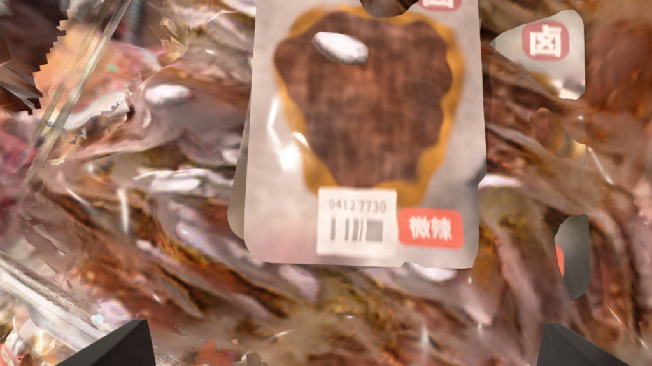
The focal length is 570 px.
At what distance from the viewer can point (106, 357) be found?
0.095 metres

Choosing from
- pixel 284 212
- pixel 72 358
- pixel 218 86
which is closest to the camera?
pixel 72 358

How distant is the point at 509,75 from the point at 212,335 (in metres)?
0.137

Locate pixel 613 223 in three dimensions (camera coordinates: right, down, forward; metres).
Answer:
(0.093, 0.013, 0.185)

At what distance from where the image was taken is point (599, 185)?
195 millimetres

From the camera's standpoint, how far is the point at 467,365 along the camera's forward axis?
16.7cm

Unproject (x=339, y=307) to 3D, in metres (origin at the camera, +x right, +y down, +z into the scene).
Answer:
(0.005, 0.044, 0.199)

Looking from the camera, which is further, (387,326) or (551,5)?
(551,5)

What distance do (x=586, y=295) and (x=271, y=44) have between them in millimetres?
143

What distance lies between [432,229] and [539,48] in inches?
3.44

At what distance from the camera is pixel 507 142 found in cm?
19.1

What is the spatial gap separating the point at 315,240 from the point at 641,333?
0.411 feet

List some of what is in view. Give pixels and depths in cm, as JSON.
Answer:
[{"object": "snack packet", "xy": [310, 194], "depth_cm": 17.4}]

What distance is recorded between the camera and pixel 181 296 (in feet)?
0.622

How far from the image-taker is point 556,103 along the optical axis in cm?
20.3

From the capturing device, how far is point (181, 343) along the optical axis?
0.638ft

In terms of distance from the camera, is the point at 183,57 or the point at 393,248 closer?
the point at 393,248

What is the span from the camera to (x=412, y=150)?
178 mm
